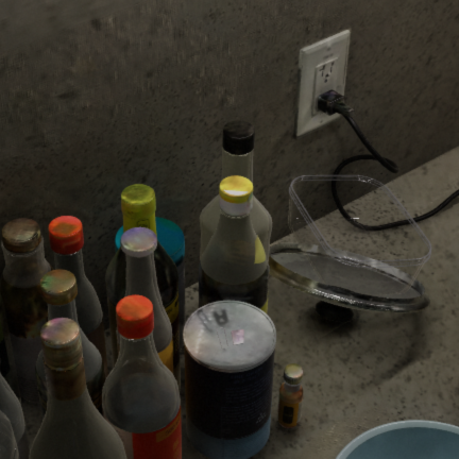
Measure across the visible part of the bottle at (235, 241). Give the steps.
Real size ≈ 12.2 cm
Edges: (232, 300), (239, 176)
Size in pixels = sqrt((239 - 232)^2 + (300 - 176)^2) = 124 px
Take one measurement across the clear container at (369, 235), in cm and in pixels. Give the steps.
Real size ≈ 14.8 cm
Edges: (293, 235), (425, 235)
Size in pixels = 425 - 293 = 132 px
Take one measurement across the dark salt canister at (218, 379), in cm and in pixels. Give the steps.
Real size ≈ 8.2 cm
Edges: (185, 379), (272, 379)
Size in pixels = 272 - 185 = 87 px
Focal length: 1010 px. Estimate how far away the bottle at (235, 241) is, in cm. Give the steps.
Distance from the camera = focal length * real size / size in pixels = 1010 * 12.2 / 124 = 99.4 cm
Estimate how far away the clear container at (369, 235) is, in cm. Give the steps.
Distance from the camera = focal length * real size / size in pixels = 1010 * 14.8 / 132 = 113.2 cm
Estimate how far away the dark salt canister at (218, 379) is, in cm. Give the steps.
Distance from the camera = focal length * real size / size in pixels = 1010 * 8.2 / 87 = 95.2 cm
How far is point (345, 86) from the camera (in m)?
1.153
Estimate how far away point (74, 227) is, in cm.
87.3
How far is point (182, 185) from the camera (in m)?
1.071
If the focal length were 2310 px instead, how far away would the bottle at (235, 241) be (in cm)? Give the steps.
Distance from the camera = focal length * real size / size in pixels = 2310 * 12.2 / 124 = 227.3 cm
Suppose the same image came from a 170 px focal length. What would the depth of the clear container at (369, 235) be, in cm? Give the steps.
Distance from the camera = focal length * real size / size in pixels = 170 * 14.8 / 132 = 19.1 cm
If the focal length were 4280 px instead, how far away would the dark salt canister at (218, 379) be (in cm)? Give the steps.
Distance from the camera = focal length * real size / size in pixels = 4280 * 8.2 / 87 = 403.4 cm
